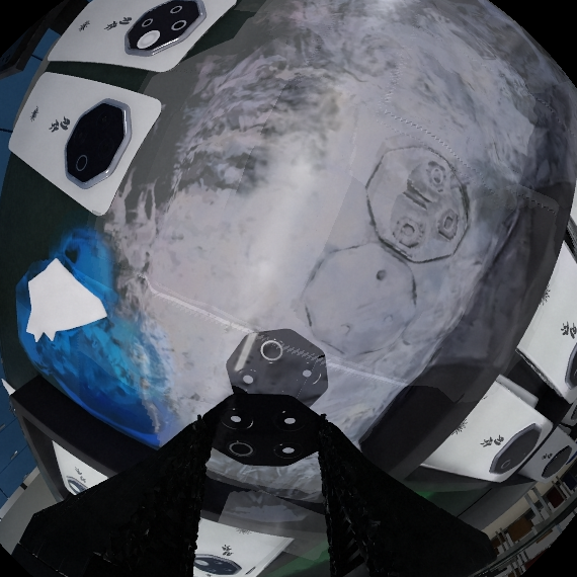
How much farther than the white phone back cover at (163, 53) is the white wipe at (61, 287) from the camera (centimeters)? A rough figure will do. 3cm.
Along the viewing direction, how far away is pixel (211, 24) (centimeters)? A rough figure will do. 9cm.
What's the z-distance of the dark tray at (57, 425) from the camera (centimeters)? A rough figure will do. 12cm.
